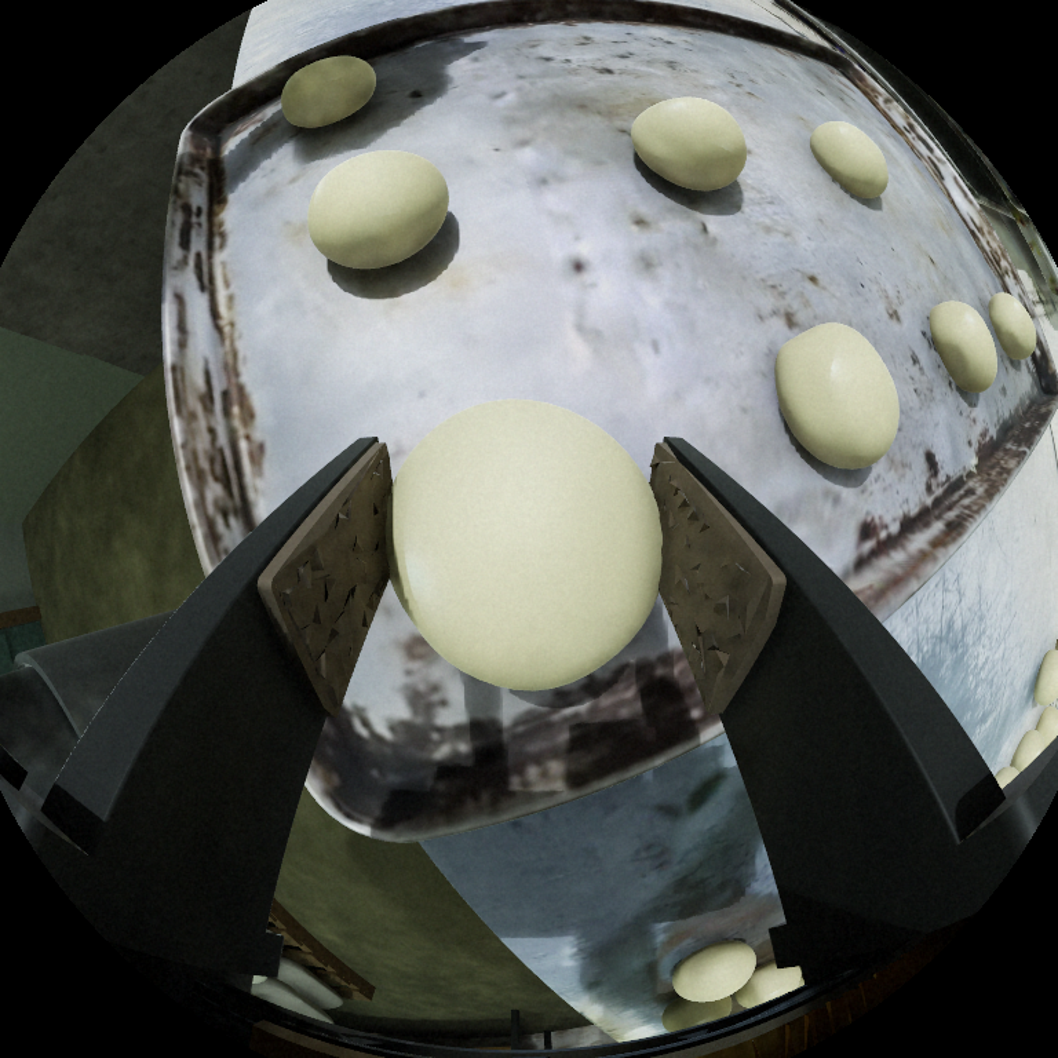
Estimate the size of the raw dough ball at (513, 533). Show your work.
Actual size ≈ 5.2 cm
Edges: (420, 440), (625, 645)
Apparent size = √((625 - 420)² + (645 - 440)²) = 290 px
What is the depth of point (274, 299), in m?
0.135
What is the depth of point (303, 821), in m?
0.967
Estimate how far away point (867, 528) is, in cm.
13.6
